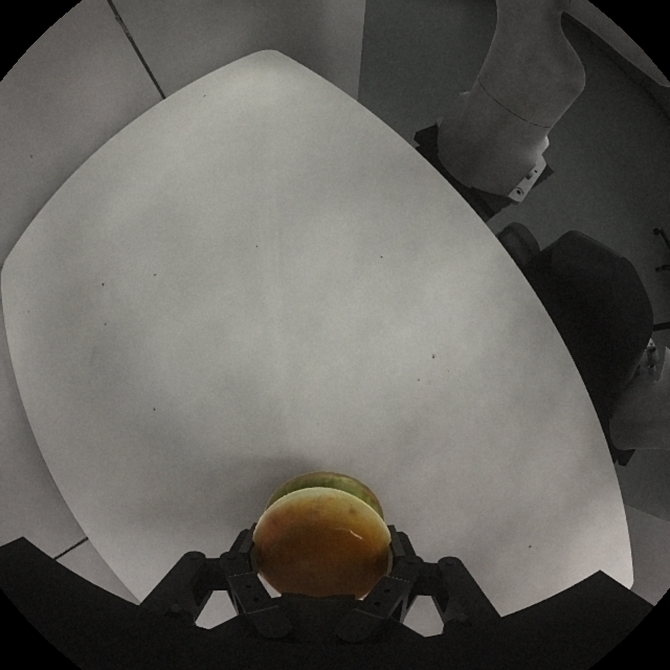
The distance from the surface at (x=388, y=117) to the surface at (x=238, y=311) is 140.7 cm.
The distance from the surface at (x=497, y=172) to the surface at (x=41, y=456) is 71.6 cm.
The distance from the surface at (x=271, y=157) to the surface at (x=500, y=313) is 27.4 cm.
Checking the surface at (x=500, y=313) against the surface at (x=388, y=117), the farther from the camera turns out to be the surface at (x=388, y=117).
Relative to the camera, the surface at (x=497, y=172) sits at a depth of 29.8 cm.
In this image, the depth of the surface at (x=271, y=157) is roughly 25.6 cm.
